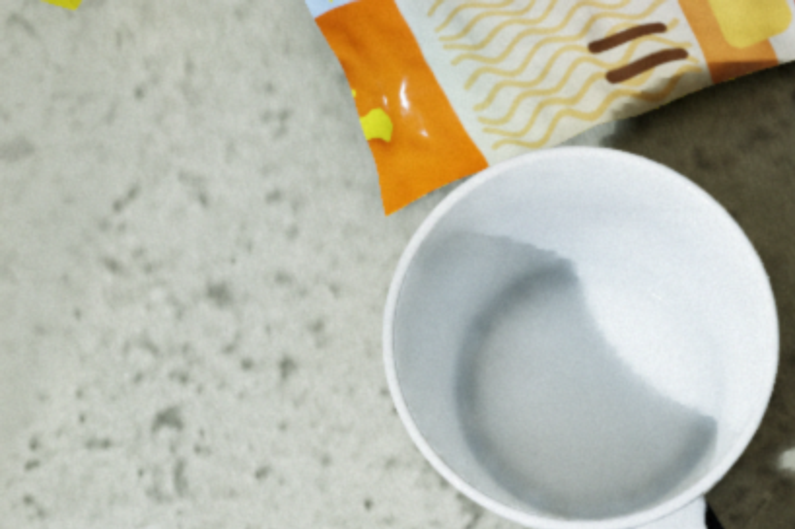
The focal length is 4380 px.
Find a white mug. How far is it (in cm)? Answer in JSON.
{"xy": [554, 351], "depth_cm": 128.5}
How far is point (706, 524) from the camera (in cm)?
121.0
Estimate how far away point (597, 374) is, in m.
1.284
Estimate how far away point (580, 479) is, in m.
1.279
